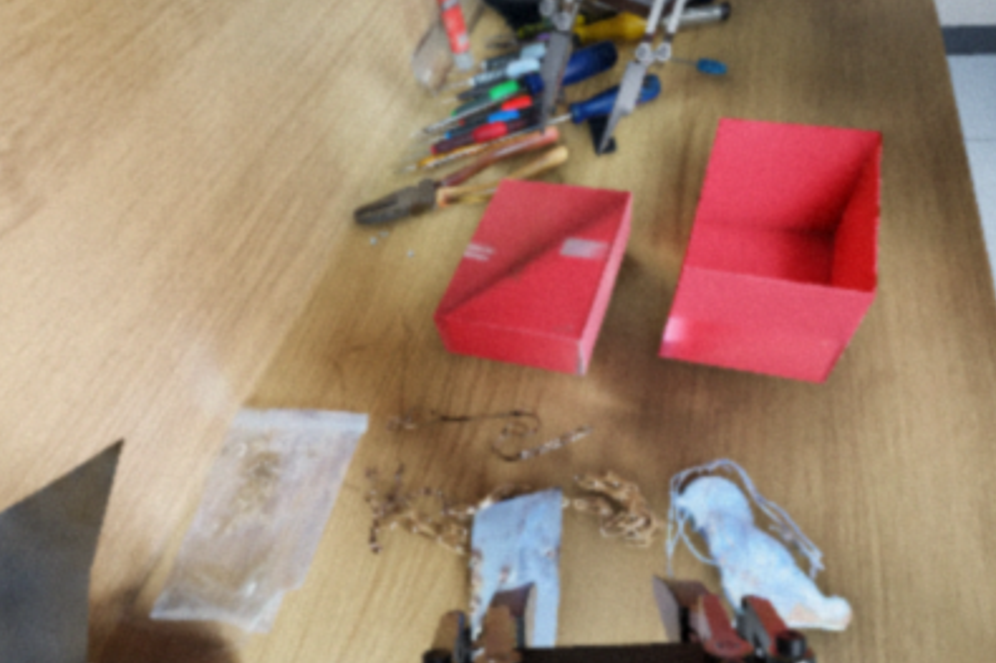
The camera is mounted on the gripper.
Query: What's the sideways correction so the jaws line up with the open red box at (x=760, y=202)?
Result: right 4.7 inches
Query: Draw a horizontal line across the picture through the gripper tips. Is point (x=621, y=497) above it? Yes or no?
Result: yes
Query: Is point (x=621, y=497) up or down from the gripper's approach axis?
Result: up
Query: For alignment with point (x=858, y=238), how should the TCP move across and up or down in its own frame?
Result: right 6.0 inches; up 6.7 inches
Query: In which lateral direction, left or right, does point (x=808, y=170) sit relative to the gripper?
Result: right
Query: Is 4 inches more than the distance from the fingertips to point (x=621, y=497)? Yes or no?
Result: yes
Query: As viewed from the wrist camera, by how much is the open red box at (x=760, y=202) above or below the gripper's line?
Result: up 8.5 inches
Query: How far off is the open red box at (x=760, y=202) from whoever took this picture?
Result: 15.0 inches
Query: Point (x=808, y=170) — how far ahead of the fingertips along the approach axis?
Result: 4.4 inches
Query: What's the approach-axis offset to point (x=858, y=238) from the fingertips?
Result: 3.0 inches
